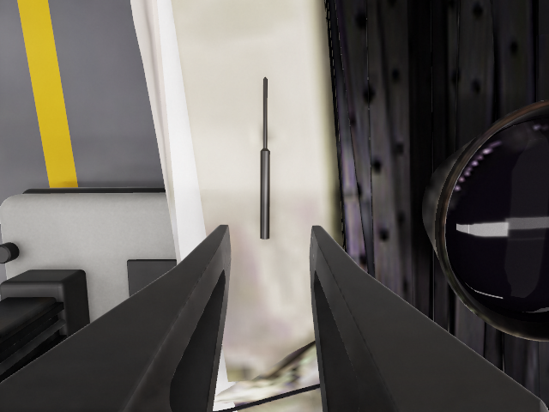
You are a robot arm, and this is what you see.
Input: The spot at (x=80, y=214) — depth?
(A) 24.5 cm (B) 128.2 cm (C) 42.5 cm (D) 73.8 cm
Output: (D) 73.8 cm
Input: I wonder if the spot at (x=322, y=339) is further away from the camera than the spot at (x=256, y=198).
(A) Yes (B) No
Output: (B) No
Input: Tell me how far into the scene the spot at (x=451, y=144) sits, measured from the camera.
(A) 12.4 cm (B) 3.5 cm (C) 6.6 cm
Output: (A) 12.4 cm
